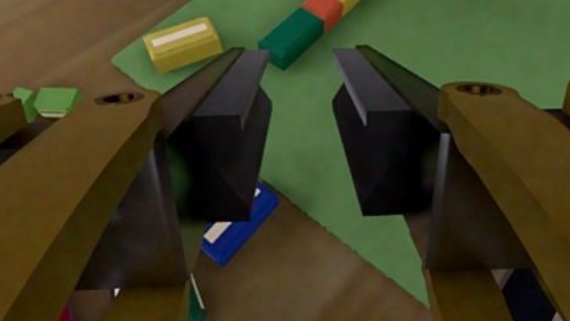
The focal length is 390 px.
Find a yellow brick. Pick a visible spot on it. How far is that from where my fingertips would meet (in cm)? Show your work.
Where the fingertips would meet: pixel (301, 80), depth ≈ 12.6 cm
Yellow brick: pixel (184, 37), depth ≈ 18.1 cm
Ahead = object depth - fingertip depth = 18.1 - 12.6 = 5.5 cm
Right of the fingertips ≈ -5.8 cm
Down from the fingertips ≈ -2.9 cm
Total distance = sqrt(ahead^2 + right^2 + down^2) = sqrt(5.5^2 + (-5.8)^2 + (-2.9)^2) = 8.5 cm
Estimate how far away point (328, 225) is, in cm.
15.3
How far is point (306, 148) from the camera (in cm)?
16.9
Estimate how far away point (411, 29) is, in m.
0.205
